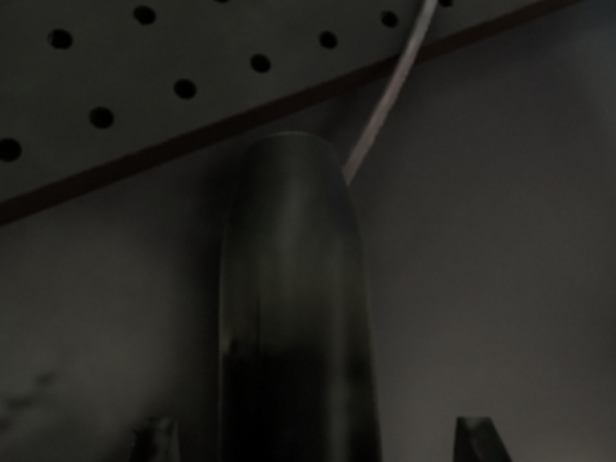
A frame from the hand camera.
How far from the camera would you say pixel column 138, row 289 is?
roughly 18.8 cm

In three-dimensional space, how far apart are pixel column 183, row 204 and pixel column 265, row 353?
roughly 6.1 cm

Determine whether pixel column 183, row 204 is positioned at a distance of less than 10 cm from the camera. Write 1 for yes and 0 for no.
0

